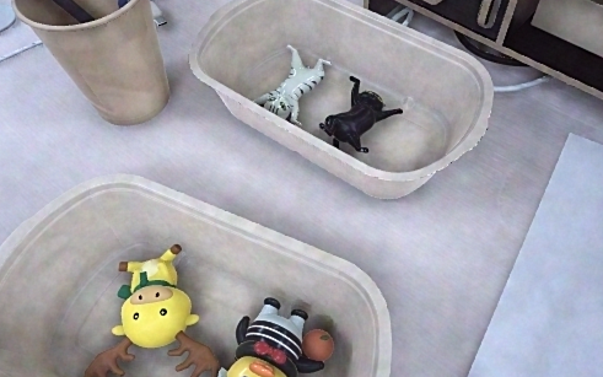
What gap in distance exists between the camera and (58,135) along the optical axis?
35.3cm

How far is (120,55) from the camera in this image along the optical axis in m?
0.299

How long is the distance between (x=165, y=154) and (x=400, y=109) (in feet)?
0.526

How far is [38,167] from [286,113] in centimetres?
16.6

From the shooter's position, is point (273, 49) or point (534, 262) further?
point (273, 49)

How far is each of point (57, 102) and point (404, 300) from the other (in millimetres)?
279

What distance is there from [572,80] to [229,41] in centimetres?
22.3

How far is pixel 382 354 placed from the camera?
211mm

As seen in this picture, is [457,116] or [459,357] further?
[457,116]

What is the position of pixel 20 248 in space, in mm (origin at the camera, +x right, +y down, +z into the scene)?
(-136, 29, 252)

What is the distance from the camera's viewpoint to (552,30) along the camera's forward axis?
0.318 m

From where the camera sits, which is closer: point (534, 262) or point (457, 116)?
point (534, 262)

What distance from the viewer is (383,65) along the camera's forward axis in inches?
13.58

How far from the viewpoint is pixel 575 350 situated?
25.1 cm

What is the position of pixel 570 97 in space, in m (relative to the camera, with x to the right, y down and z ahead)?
(0.189, -0.064, 0.347)

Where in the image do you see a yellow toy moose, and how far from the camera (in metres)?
(157, 318), 0.248 metres

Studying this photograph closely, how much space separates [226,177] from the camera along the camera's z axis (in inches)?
12.82

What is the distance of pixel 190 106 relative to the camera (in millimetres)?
361
